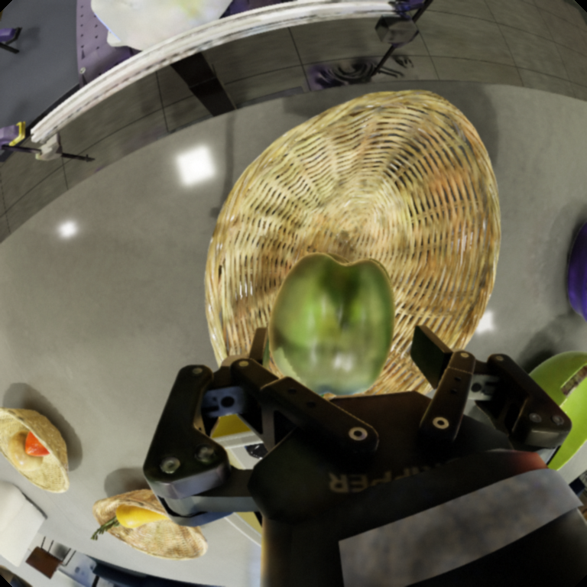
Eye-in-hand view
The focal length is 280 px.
Q1. I need to know which is nearer the camera, the wicker basket seen at column 329, row 221 or the green bell pepper seen at column 338, row 339.
A1. Of the wicker basket seen at column 329, row 221 and the green bell pepper seen at column 338, row 339, the one in front from the camera's view is the green bell pepper.

Q2. Estimate the real-world distance between the wicker basket seen at column 329, row 221 and the spot at pixel column 196, row 135.
A2. As the crow flies, the wicker basket seen at column 329, row 221 to the spot at pixel column 196, row 135 is 0.119 m.

Q3. Taking 0.35 m as the threshold, is the spot at pixel column 156, row 158 beyond it from the camera? Yes or no?
A3. no

